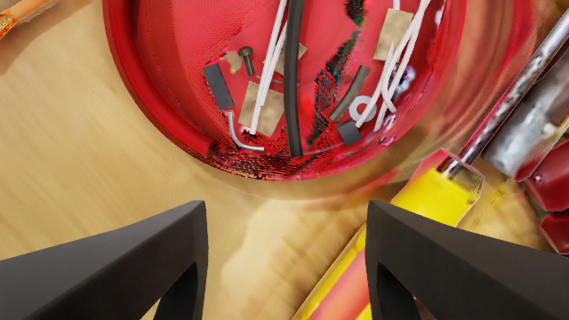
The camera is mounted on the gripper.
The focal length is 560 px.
- offset from gripper axis to the white wires located at (x=414, y=29) (centimetres; positive means right and up): 4.3, 2.5
- pre-approach end effector alignment for the grey-brown curved strip (centimetres; count right and up as positive): 2.6, 0.8
- the small beige rectangular plate located at (x=396, y=23) lateral position vs fingertips (centimetres; count right as positive): 3.7
- fingertip move to the small dark grey block located at (x=220, y=99) (centimetres; use signs: + is right and up and forward): -2.3, 0.1, 8.4
- tool-frame planar end effector move to the spot at (x=363, y=275) (centimetres; positive means right and up): 2.7, -5.3
